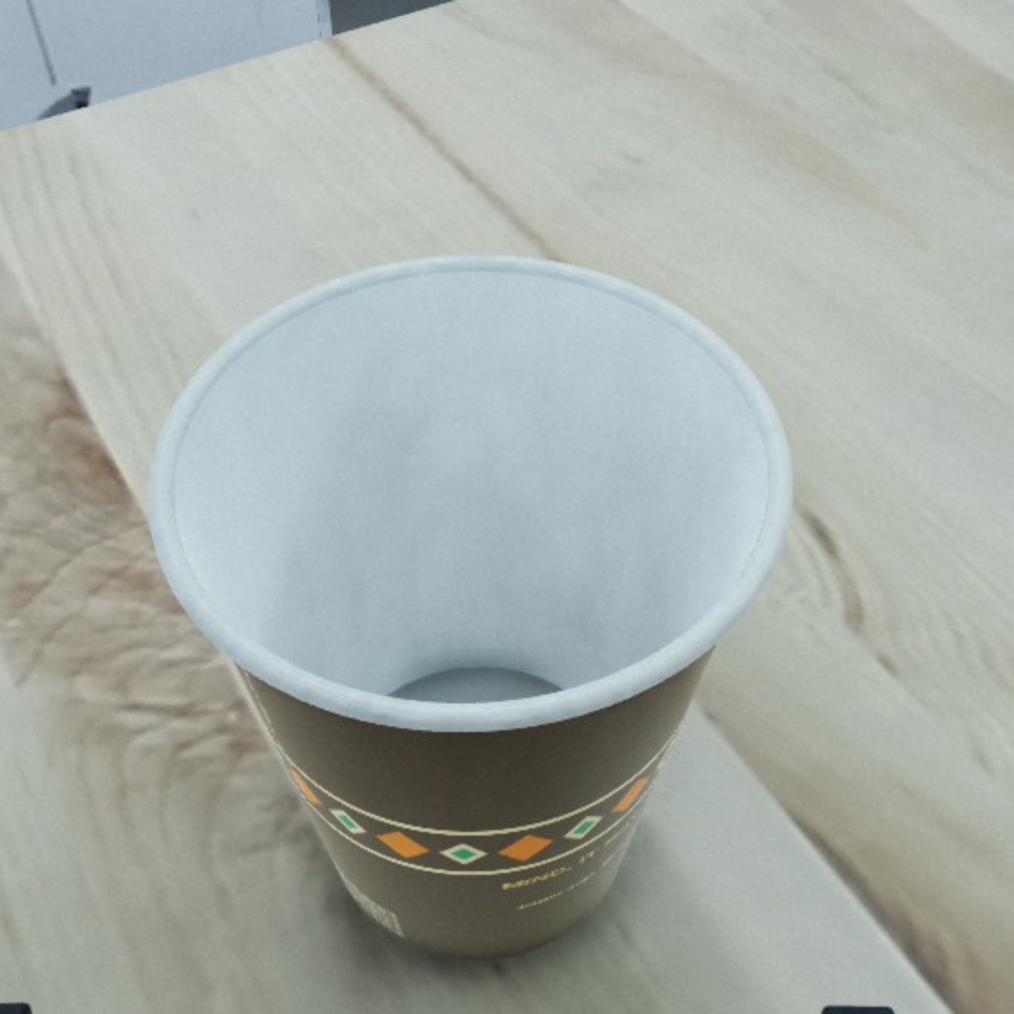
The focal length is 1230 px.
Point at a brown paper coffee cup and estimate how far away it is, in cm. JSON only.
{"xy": [515, 438], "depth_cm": 22.1}
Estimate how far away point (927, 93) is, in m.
0.433
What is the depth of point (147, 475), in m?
0.315
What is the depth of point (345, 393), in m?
0.206
